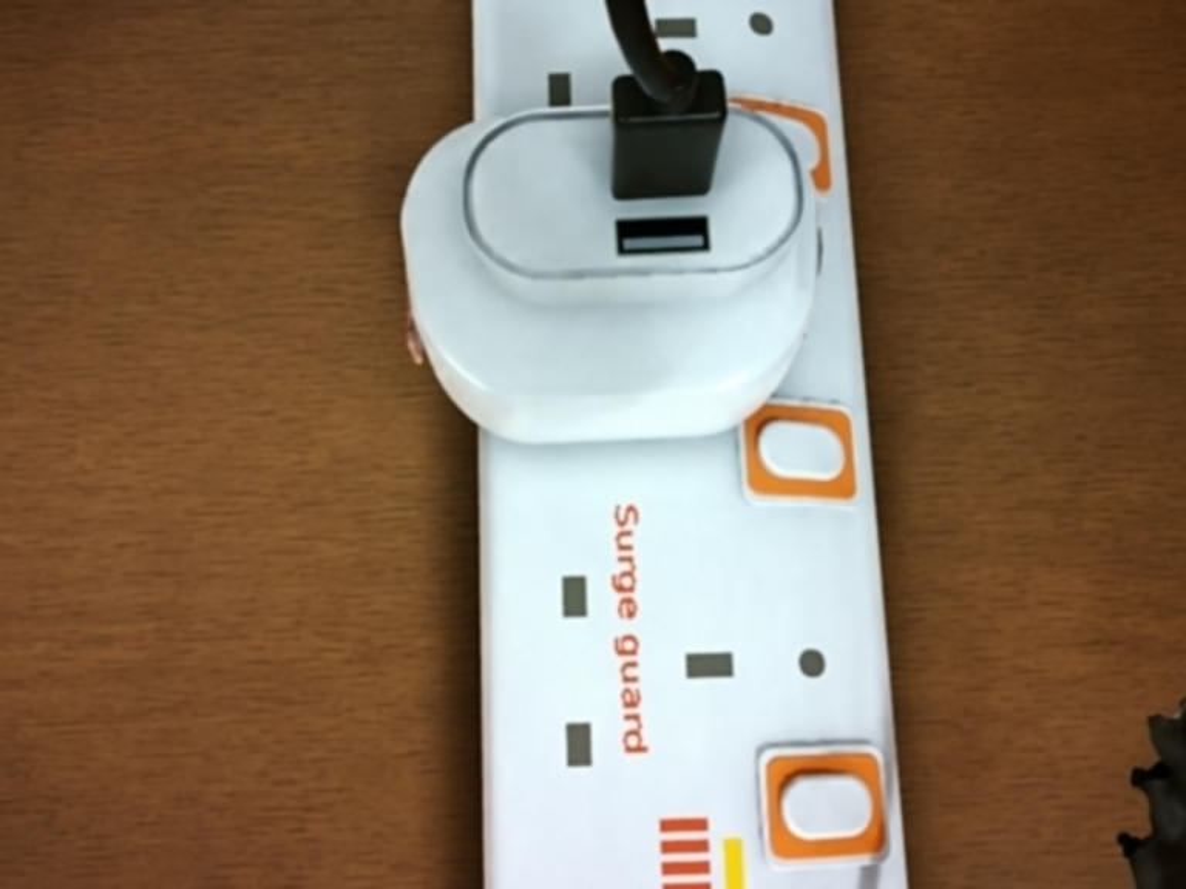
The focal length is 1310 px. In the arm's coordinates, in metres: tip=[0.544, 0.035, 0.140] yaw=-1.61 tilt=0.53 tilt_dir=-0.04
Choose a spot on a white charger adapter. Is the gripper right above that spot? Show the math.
White charger adapter: at (558, 349)
Going straight down, the gripper lands at: (555, 772)
Error right in the image ≈ 0.001 m
Error up in the image ≈ 0.057 m
Image right, in the arm's axes = (cos(yaw), sin(yaw)) = (cos(-1.61), sin(-1.61)) = (-0.039, -0.999)
Image up, in the arm's axes = (-sin(yaw), cos(yaw)) = (0.999, -0.039)
Move = error right * image right + error up * image up = 0.001 * (-0.039, -0.999) + 0.057 * (0.999, -0.039) = (0.057, -0.003) m
Goal = tip + move = (0.544, 0.035) + (0.057, -0.003) = (0.601, 0.032) m
Distance to move = sqrt(0.057^2 + (-0.003)^2) = 0.057 m
Lined up (within 0.02 m)? 0.057 >= 0.02, so no
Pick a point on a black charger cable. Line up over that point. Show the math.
Black charger cable: at (635, 16)
Going straight down, the gripper lands at: (555, 772)
Error right in the image ≈ 0.010 m
Error up in the image ≈ 0.075 m
Image right, in the arm's axes = (cos(yaw), sin(yaw)) = (cos(-1.61), sin(-1.61)) = (-0.039, -0.999)
Image up, in the arm's axes = (-sin(yaw), cos(yaw)) = (0.999, -0.039)
Move = error right * image right + error up * image up = 0.010 * (-0.039, -0.999) + 0.075 * (0.999, -0.039) = (0.075, -0.013) m
Goal = tip + move = (0.544, 0.035) + (0.075, -0.013) = (0.619, 0.022) m
Distance to move = sqrt(0.075^2 + (-0.013)^2) = 0.076 m
Lined up to begin with (within 0.02 m)? 0.076 >= 0.02, so no
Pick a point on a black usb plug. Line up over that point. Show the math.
Black usb plug: at (643, 144)
Going straight down, the gripper lands at: (555, 772)
Error right in the image ≈ 0.012 m
Error up in the image ≈ 0.076 m
Image right, in the arm's axes = (cos(yaw), sin(yaw)) = (cos(-1.61), sin(-1.61)) = (-0.039, -0.999)
Image up, in the arm's axes = (-sin(yaw), cos(yaw)) = (0.999, -0.039)
Move = error right * image right + error up * image up = 0.012 * (-0.039, -0.999) + 0.076 * (0.999, -0.039) = (0.075, -0.015) m
Goal = tip + move = (0.544, 0.035) + (0.075, -0.015) = (0.619, 0.020) m
Distance to move = sqrt(0.075^2 + (-0.015)^2) = 0.076 m
Lined up to begin with (within 0.02 m)? 0.076 >= 0.02, so no
